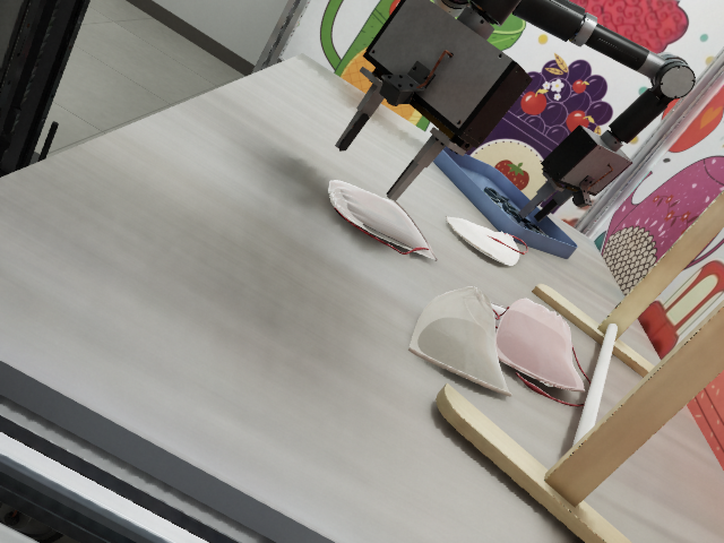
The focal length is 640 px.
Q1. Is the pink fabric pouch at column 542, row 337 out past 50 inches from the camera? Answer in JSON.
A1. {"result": false}

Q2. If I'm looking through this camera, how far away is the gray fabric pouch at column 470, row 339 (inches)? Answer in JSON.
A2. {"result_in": 22.6}

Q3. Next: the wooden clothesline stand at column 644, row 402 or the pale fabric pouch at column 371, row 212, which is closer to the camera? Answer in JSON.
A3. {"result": "wooden clothesline stand"}

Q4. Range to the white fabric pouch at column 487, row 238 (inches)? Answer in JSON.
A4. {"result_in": 35.2}

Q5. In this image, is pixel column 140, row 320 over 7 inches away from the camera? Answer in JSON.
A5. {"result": true}

